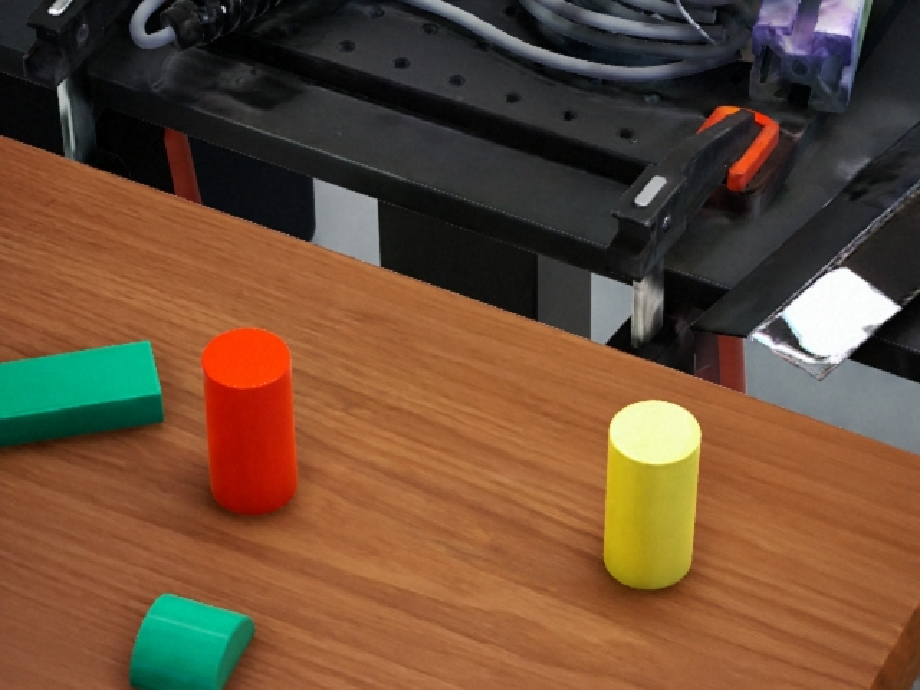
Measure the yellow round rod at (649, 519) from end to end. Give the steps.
Real size: about 6.6 cm
Edges: (647, 589), (655, 401)
Size in the image = sqrt((655 - 647)^2 + (589 - 401)^2) = 188 px
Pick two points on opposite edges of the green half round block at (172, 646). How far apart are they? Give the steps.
Real size: about 3.4 cm
Edges: (136, 636), (236, 664)
Size in the image = sqrt((236 - 136)^2 + (664 - 636)^2) = 104 px
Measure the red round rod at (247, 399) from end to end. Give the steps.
Real size: about 6.7 cm
Edges: (244, 327), (254, 514)
Size in the image = sqrt((254 - 244)^2 + (514 - 327)^2) = 187 px
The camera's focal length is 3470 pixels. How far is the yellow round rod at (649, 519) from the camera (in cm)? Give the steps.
Distance = focal length * real size / size in the image = 3470 * 6.6 / 188 = 121.8 cm
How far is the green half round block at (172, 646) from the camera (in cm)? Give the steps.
Distance = focal length * real size / size in the image = 3470 * 3.4 / 104 = 113.4 cm
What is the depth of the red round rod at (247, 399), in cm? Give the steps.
Distance = focal length * real size / size in the image = 3470 * 6.7 / 187 = 124.3 cm
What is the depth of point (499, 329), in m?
1.256
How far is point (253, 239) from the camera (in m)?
1.293
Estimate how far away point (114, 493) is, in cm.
119.6
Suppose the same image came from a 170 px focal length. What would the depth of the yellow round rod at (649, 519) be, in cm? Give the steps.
Distance = focal length * real size / size in the image = 170 * 6.6 / 188 = 6.0 cm
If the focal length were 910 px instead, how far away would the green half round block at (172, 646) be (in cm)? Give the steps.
Distance = focal length * real size / size in the image = 910 * 3.4 / 104 = 29.8 cm
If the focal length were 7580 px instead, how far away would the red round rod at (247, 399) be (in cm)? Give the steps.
Distance = focal length * real size / size in the image = 7580 * 6.7 / 187 = 271.6 cm
